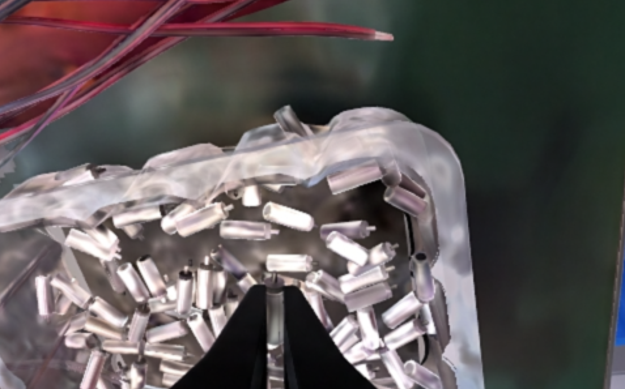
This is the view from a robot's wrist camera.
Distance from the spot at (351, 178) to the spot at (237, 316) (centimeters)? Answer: 5.4 centimeters
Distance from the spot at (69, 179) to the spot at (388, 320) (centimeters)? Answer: 10.1 centimeters
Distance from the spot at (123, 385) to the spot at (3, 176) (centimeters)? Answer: 8.2 centimeters
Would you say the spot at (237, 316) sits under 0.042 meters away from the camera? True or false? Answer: False
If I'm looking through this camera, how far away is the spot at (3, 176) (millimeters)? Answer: 163 millimeters
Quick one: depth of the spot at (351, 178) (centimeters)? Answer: 13.6 centimeters
